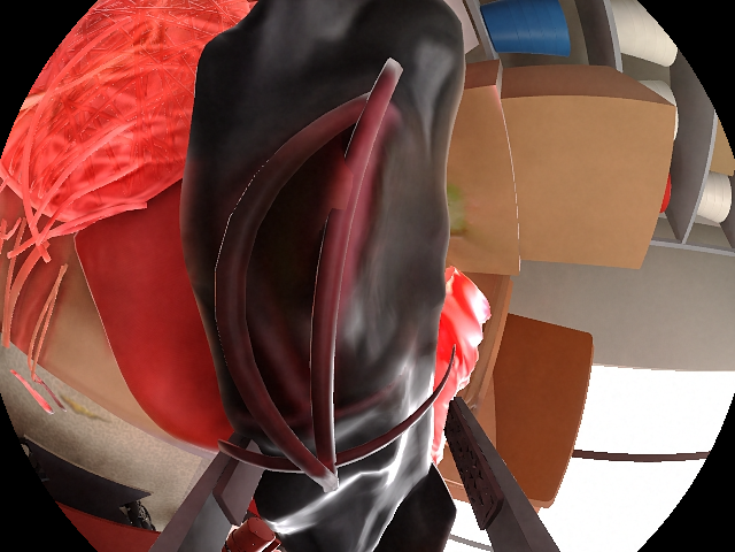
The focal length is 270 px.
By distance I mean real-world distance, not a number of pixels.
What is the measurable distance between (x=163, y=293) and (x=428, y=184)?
6.23 inches

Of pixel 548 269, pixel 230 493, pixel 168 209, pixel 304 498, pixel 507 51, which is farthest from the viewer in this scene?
pixel 548 269

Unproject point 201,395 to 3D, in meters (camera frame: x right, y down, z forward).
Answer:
(-0.103, 0.074, 0.131)

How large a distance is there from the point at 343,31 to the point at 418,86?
34 mm

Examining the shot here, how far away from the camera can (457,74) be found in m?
0.084

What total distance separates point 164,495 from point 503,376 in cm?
106.9

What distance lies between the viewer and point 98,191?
0.276 ft

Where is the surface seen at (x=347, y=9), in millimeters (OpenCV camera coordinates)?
(-7, -91, 58)

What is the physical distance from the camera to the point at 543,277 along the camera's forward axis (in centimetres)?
115.2

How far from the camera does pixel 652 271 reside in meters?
0.808

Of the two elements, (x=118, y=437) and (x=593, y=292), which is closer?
(x=118, y=437)

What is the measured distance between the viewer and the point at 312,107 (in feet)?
0.186

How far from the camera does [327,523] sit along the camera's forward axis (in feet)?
0.328

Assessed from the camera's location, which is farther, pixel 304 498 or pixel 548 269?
pixel 548 269

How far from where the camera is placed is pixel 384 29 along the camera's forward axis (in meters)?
0.063

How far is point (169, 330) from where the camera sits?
0.125 m

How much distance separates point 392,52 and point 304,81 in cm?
3.1
